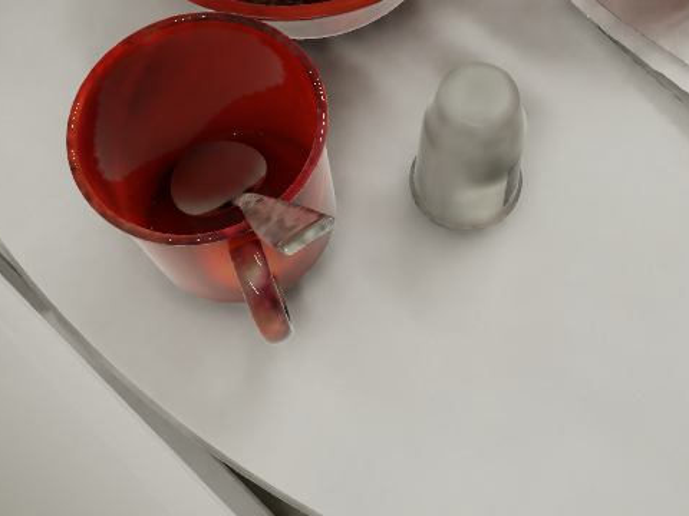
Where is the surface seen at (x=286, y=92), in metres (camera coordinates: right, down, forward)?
(-0.022, -0.063, 0.323)

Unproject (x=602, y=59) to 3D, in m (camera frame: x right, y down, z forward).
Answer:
(0.113, -0.087, 0.370)

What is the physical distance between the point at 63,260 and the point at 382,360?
139mm

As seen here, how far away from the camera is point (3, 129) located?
0.38m

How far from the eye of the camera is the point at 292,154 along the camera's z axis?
14.25 inches

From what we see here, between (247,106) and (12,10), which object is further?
(12,10)

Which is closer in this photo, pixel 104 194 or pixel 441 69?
pixel 104 194

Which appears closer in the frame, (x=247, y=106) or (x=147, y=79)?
(x=147, y=79)

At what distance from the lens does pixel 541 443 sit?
1.037 feet

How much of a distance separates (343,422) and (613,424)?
0.333 feet

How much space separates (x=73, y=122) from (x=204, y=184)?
0.07 m

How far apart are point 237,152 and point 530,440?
0.16 meters

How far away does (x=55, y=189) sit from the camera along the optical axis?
1.203ft

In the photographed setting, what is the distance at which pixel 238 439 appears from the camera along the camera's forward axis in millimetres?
325

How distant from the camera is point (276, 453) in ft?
1.05

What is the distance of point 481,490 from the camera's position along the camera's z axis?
1.023 ft

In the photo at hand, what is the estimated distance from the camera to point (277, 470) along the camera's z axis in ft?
1.05
